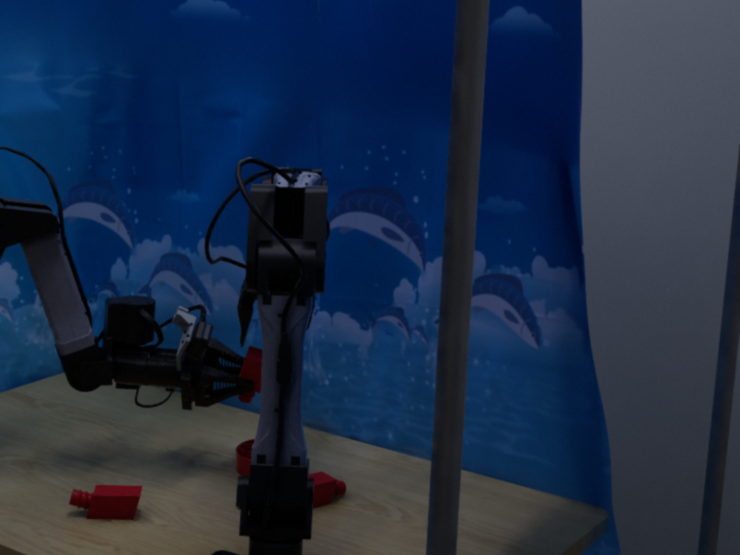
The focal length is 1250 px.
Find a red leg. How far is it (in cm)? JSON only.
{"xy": [115, 498], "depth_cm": 165.8}
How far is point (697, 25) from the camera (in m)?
2.360
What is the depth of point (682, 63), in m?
2.385
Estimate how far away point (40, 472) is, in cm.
181.4
